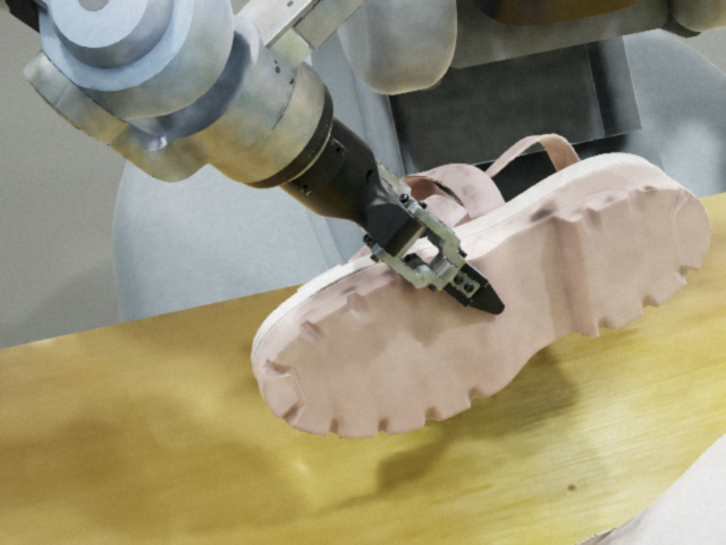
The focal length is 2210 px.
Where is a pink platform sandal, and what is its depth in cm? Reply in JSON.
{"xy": [596, 256], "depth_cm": 130.6}
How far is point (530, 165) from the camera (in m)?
1.65
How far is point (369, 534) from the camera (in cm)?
135.6
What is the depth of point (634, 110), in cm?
162.9
